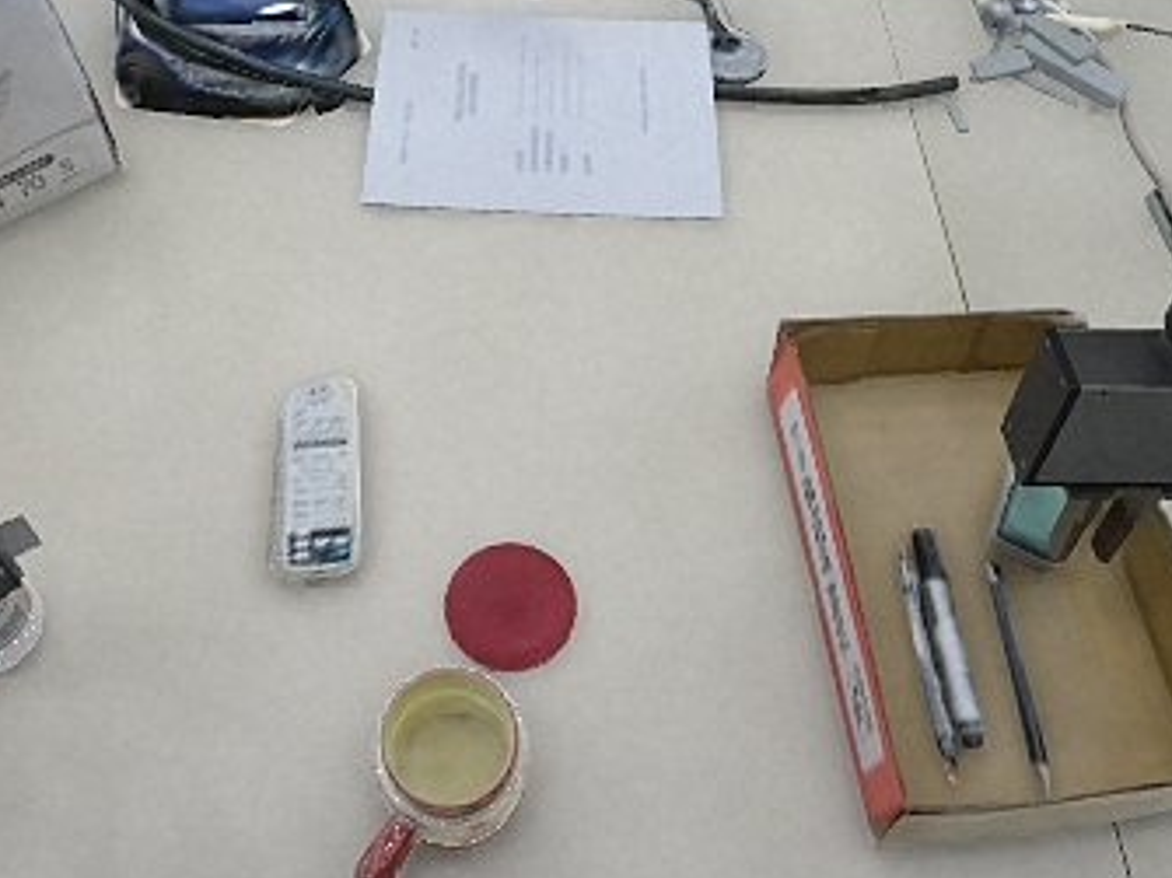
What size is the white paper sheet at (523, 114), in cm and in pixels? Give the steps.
Actual span ≈ 29.5 cm
Opposite edges: (375, 108), (716, 122)
Span in pixels = √((716 − 375)² + (122 − 108)²) = 341 px
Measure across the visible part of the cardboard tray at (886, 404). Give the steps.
Actual span ≈ 35.3 cm
Opposite edges: (957, 312), (1079, 828)
Span in pixels = √((1079 − 957)² + (828 − 312)²) = 530 px
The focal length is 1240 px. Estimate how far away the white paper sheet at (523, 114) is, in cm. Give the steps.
Distance from the camera = focal length × actual span ÷ span in pixels = 1240 × 29.5 ÷ 341 = 107.3 cm
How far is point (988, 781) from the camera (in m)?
0.791
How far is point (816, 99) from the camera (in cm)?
109.7
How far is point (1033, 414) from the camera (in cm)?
67.4
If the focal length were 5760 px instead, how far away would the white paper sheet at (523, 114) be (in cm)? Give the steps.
Distance from the camera = focal length × actual span ÷ span in pixels = 5760 × 29.5 ÷ 341 = 498.3 cm
